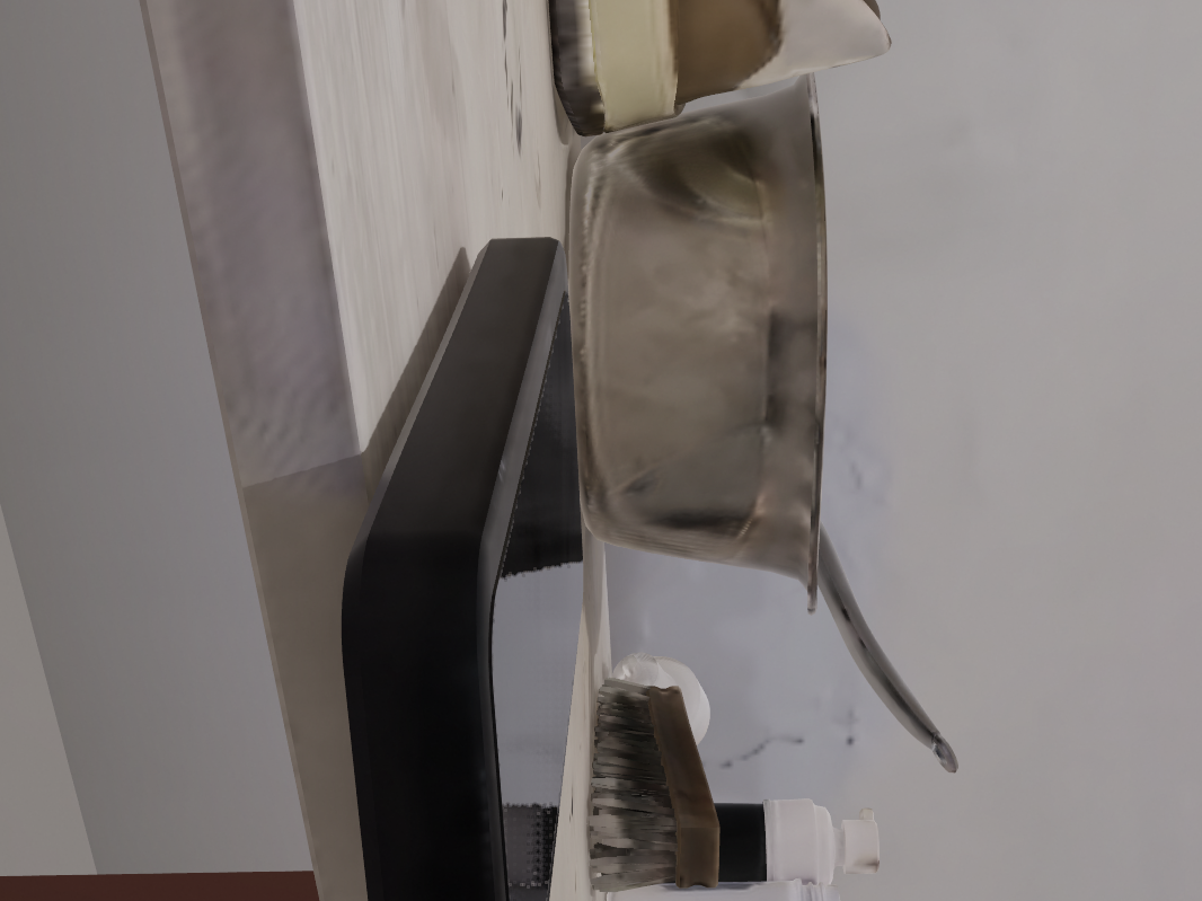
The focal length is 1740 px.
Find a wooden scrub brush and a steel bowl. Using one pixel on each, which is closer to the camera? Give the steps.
Wooden scrub brush: at (637, 742), depth ~ 71.5 cm
Steel bowl: at (744, 359), depth ~ 59.9 cm
Compare the depths: 59.9 < 71.5
Answer: steel bowl
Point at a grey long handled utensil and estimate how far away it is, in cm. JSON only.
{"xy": [828, 576], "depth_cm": 65.0}
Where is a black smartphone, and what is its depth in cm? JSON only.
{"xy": [421, 584], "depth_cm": 19.3}
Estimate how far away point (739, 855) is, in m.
0.841
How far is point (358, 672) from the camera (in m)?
0.193
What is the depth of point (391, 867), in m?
0.202
